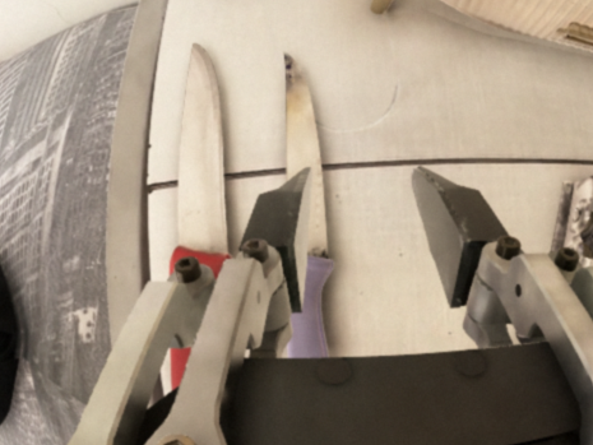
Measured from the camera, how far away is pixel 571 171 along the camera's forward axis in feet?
0.579

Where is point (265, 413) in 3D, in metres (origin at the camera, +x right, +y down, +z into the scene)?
(-0.004, 0.023, 0.042)

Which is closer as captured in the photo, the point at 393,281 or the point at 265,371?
the point at 265,371

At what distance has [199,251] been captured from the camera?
198 millimetres

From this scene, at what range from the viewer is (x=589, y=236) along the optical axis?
0.153 m

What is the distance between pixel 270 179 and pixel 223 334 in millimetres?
166

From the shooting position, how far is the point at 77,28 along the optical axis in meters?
0.413

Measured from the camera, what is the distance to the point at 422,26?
0.202 m

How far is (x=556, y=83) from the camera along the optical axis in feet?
0.599

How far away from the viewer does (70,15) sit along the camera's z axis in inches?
15.85

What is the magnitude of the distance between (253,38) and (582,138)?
21.5 centimetres

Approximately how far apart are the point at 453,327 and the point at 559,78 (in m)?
0.171

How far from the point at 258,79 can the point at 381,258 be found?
0.129 meters

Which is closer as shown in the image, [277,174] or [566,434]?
[566,434]

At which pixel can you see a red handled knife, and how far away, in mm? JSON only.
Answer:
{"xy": [208, 190], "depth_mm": 208}

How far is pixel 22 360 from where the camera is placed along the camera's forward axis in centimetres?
35.6

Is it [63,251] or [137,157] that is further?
[63,251]

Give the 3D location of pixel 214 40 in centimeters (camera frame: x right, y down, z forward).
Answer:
(-5.7, -12.1, 22.6)
